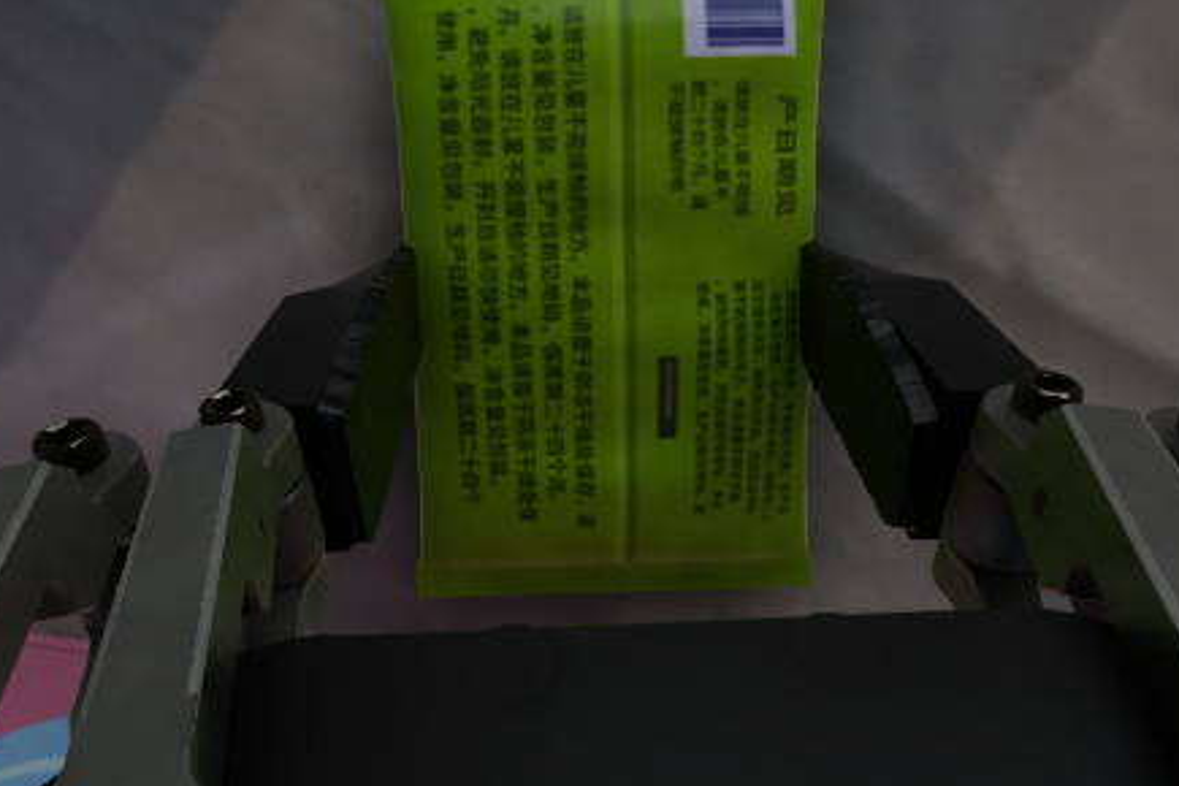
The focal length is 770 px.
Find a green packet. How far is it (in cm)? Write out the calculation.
Pixel: (592, 256)
Opposite edges: (414, 255), (807, 243)
Size in pixels = √((807 − 414)² + (255 − 243)²) = 393 px
Physical size ≈ 5.9 cm
Distance = focal length × physical size / size in pixels = 770 × 5.9 / 393 = 11.6 cm
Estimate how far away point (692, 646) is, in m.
0.05
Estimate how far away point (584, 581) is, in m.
0.14
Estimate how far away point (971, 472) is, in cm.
7.4
